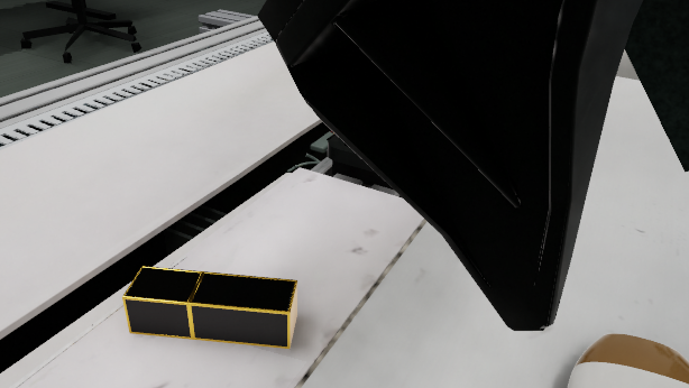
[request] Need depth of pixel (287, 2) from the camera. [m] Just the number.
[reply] 0.103
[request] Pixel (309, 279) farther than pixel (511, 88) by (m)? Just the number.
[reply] 0.193
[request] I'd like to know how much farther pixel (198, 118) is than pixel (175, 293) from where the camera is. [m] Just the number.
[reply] 0.217
